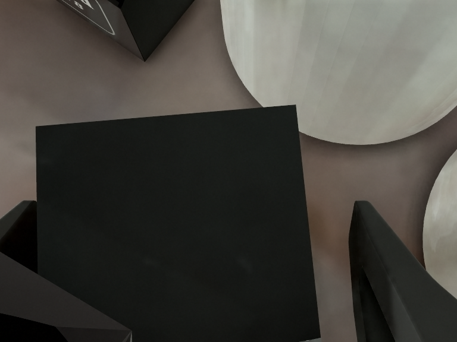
Find: distance between gripper tips and the spot at (155, 27). In centimeters, please. Answer: 9.5
How far forward until the jaws are level with the spot at (16, 139) in centimeters? Answer: 7.1
Are you pointing at the spot at (16, 139) closely enough that the miss is under 3.3 centimetres? Answer: No
